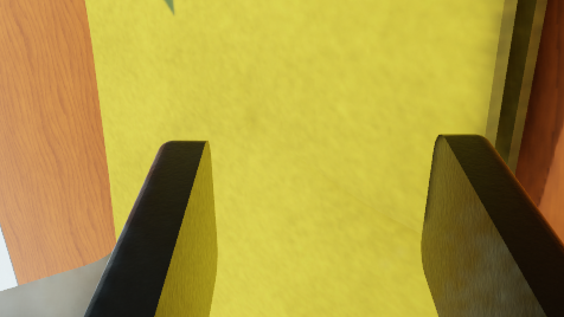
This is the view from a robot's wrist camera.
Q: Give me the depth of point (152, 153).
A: 21.0cm
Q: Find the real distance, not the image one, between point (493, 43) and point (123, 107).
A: 15.2cm
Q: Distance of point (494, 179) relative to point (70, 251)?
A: 31.3cm
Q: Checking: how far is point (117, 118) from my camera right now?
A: 22.0cm
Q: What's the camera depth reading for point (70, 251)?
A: 33.2cm
